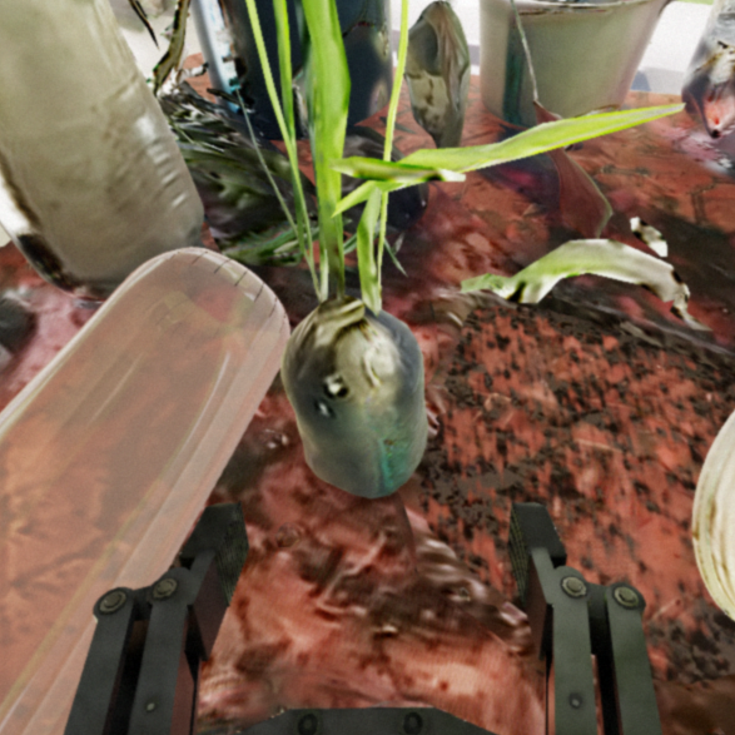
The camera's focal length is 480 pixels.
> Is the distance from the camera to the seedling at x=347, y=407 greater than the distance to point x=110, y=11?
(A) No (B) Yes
A
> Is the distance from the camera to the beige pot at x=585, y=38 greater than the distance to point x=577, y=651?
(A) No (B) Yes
B
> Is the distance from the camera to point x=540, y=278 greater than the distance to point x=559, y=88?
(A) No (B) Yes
A
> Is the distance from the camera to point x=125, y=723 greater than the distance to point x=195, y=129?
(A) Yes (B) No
B
